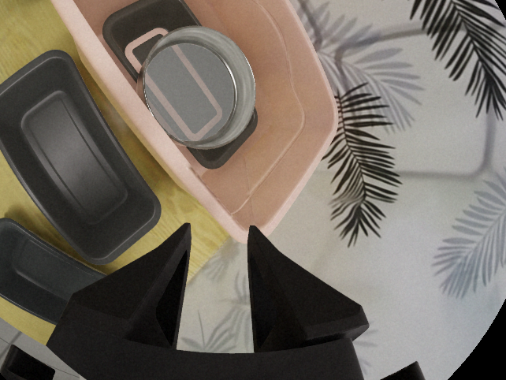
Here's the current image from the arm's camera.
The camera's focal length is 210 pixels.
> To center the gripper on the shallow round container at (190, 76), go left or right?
left
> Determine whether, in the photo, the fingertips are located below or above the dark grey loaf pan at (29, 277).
Above
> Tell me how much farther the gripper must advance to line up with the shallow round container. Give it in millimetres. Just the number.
192
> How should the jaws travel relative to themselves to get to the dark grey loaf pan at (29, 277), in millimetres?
289 left, 154 down and 14 forward
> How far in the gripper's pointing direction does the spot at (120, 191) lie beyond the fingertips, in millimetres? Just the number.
146
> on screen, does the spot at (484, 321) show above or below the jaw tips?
Below
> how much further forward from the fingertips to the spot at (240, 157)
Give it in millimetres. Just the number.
210
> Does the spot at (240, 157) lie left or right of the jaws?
right
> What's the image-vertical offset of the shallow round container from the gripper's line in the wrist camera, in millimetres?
76 up
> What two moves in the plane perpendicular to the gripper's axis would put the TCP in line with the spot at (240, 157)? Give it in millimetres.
24 right and 43 down
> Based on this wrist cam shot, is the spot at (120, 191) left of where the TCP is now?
Yes
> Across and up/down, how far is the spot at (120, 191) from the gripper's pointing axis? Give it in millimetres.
145 left and 69 down
